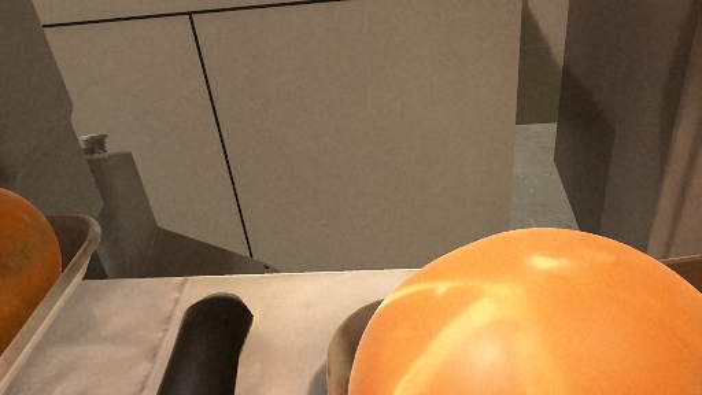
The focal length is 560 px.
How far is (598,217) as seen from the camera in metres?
1.320

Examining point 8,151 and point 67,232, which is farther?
point 8,151

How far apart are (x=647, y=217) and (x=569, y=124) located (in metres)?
0.631

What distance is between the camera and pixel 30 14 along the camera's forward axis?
54.1 centimetres

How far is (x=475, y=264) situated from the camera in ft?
0.484

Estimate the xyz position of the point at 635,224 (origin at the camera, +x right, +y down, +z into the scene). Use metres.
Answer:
(0.539, 0.051, 1.071)

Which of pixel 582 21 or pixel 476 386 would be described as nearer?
pixel 476 386

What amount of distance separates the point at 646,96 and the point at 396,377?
1028 millimetres

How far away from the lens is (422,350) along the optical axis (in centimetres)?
13.2

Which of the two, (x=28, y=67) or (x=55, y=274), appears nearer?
(x=55, y=274)

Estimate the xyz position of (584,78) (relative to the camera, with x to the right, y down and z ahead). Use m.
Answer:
(0.583, -0.296, 1.409)

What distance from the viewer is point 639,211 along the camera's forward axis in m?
1.047

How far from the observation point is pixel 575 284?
5.20 inches

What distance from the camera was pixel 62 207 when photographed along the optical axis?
0.571 meters

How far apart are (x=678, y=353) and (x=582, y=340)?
21 mm

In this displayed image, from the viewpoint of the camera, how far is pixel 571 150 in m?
1.575

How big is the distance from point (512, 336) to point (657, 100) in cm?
97.3
